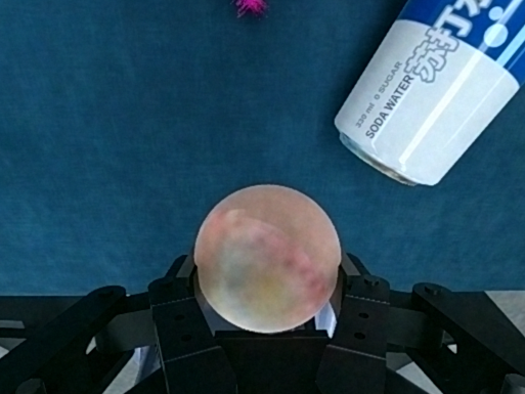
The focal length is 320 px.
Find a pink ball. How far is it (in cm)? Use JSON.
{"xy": [285, 266], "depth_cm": 10.9}
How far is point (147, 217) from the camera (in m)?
0.236
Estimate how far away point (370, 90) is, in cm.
15.1
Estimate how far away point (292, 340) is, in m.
0.082
